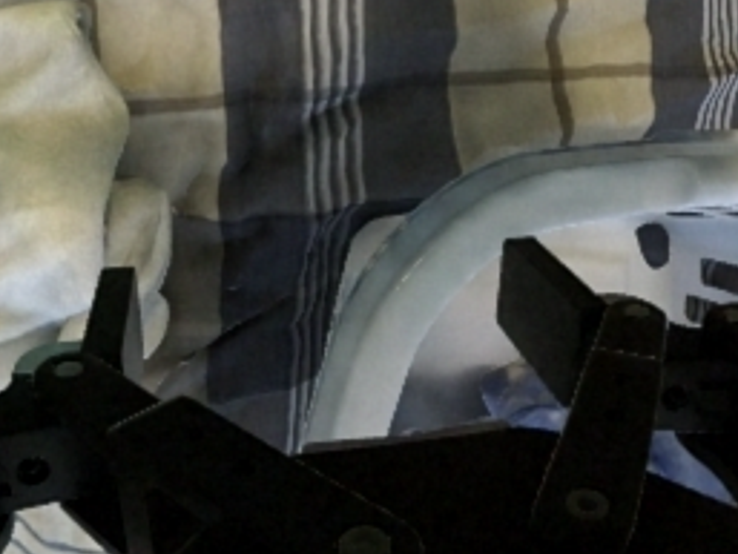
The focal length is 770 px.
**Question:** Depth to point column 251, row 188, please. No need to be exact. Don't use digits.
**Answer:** Forty-six centimetres.

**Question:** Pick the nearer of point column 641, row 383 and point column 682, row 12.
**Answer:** Point column 641, row 383.

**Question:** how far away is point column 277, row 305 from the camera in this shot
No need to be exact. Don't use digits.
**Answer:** Fifty centimetres.

